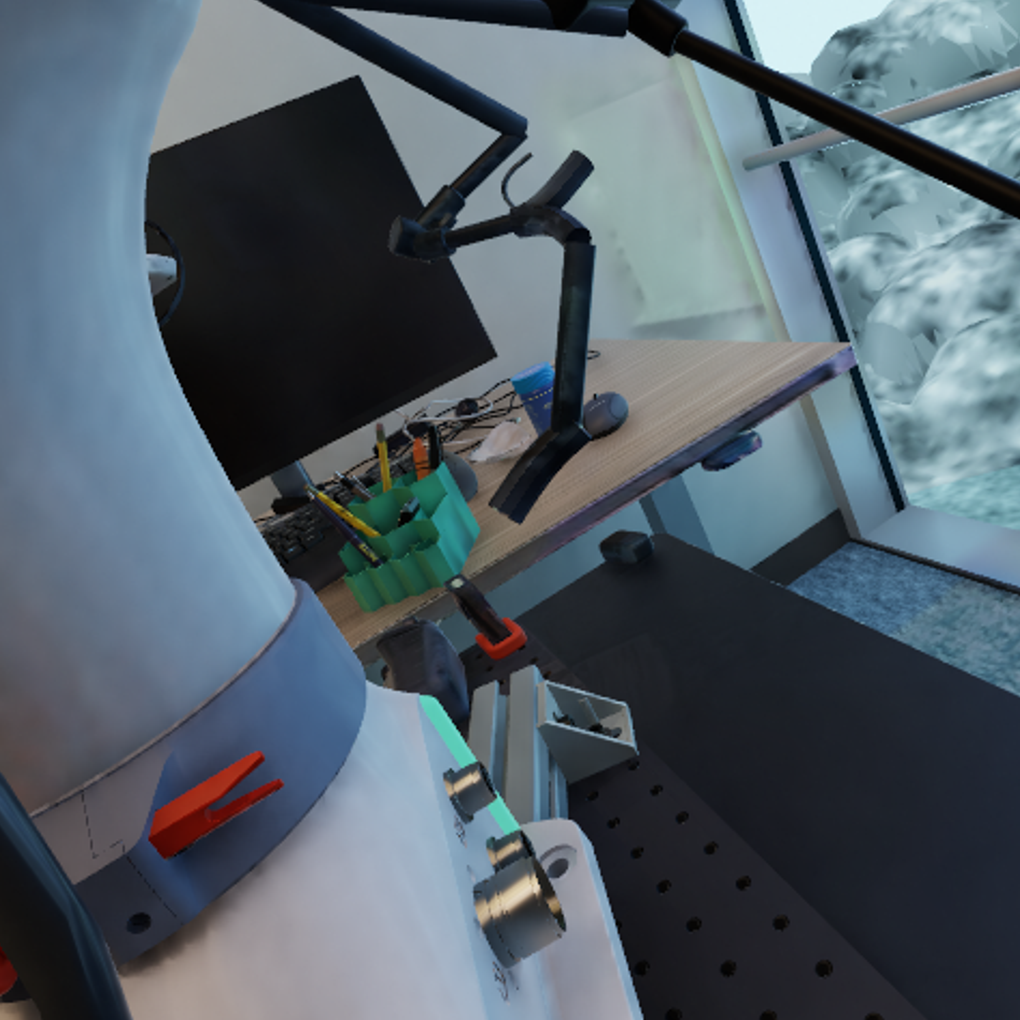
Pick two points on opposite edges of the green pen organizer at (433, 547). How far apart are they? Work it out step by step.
Real size ≈ 13.5 cm
Edges: (342, 558), (471, 513)
Size in pixels = √((471 − 342)² + (558 − 513)²) = 137 px
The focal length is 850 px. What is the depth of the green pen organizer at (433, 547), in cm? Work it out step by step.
Depth = focal length × real size / size in pixels = 850 × 13.5 / 137 = 83.8 cm
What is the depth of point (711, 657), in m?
0.509
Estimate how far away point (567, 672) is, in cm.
53.5
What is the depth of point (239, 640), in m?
0.220
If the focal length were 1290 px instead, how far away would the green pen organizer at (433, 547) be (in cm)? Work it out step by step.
Depth = focal length × real size / size in pixels = 1290 × 13.5 / 137 = 127.1 cm
